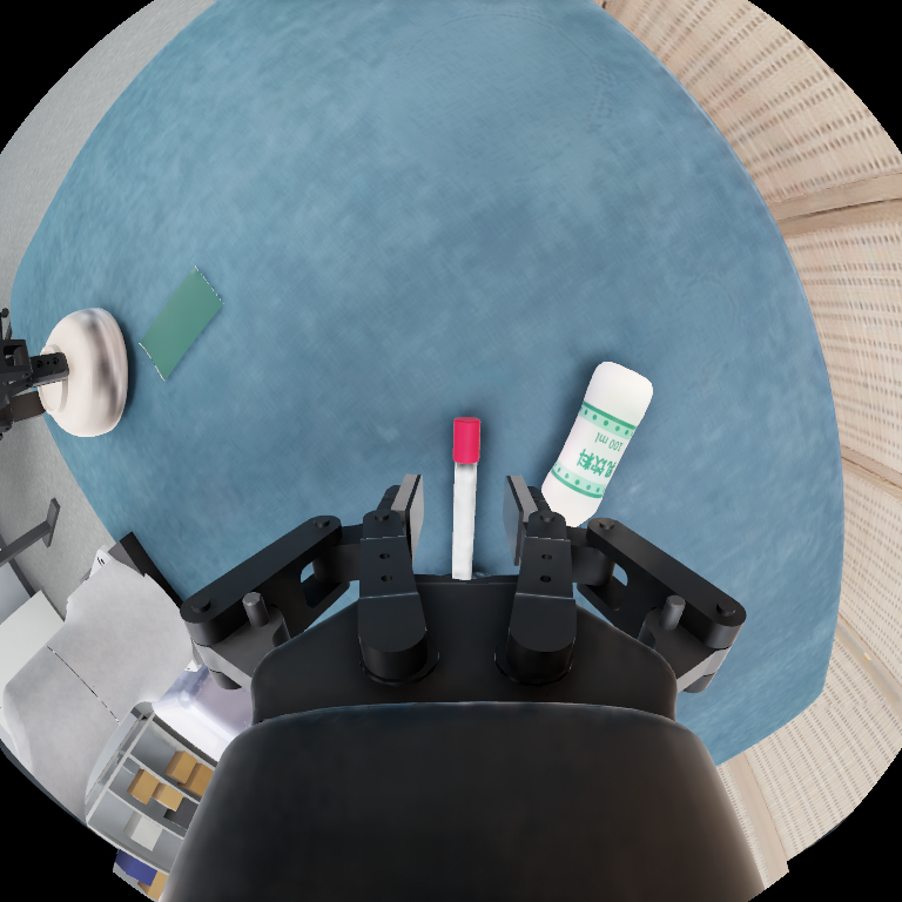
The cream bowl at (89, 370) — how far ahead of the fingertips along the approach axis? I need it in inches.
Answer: 1.9 inches.
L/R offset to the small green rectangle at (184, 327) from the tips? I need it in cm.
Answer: 20.7 centimeters left.
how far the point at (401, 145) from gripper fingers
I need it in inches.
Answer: 8.6 inches.
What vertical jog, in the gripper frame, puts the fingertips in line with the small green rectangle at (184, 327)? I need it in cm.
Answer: 9.0 centimeters up.
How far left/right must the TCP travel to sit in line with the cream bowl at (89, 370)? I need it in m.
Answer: 0.285 meters left.
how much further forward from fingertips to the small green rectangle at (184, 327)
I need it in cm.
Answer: 9.1 centimeters.
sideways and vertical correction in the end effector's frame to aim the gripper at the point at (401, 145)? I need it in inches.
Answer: 1.5 inches left, 7.8 inches up.
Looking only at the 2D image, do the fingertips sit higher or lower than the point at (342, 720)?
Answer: Higher.
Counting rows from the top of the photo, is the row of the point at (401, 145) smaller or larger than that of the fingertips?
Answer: Smaller.
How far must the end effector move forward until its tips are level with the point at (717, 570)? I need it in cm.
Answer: 8.2 centimeters.
